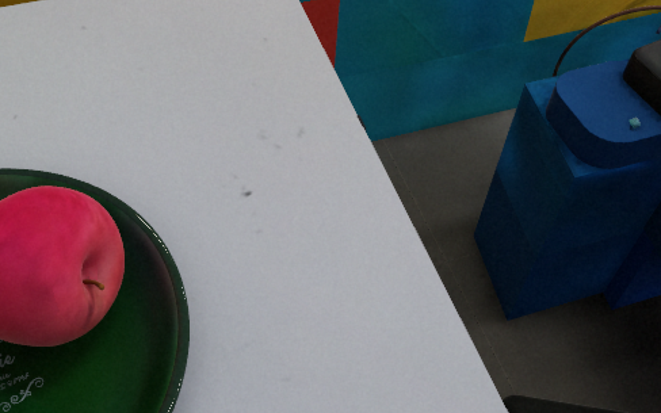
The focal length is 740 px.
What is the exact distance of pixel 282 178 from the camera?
45.6cm

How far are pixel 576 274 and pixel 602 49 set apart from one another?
18.02 inches

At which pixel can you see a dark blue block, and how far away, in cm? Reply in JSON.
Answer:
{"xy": [638, 283], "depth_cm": 101.9}

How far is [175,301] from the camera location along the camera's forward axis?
1.185ft

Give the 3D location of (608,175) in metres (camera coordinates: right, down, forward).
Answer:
(0.299, -0.033, 0.831)

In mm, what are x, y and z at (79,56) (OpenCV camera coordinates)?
(-179, -107, 520)

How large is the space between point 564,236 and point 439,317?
1.806 ft

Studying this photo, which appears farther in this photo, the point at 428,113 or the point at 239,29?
the point at 428,113

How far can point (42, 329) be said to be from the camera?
0.324 meters

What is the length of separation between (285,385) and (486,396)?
10.0 cm

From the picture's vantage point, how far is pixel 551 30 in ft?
3.890

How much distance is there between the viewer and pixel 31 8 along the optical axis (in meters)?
0.552

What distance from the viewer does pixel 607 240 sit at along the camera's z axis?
37.59 inches

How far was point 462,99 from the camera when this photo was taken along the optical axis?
4.083 feet

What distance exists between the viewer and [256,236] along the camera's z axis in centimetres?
42.7

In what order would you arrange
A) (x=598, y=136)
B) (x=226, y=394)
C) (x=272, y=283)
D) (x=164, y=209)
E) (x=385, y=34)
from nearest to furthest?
(x=226, y=394), (x=272, y=283), (x=164, y=209), (x=598, y=136), (x=385, y=34)

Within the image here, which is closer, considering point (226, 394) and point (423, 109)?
point (226, 394)

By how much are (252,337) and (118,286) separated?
7.4 centimetres

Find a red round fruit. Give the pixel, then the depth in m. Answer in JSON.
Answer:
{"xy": [49, 238], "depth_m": 0.317}
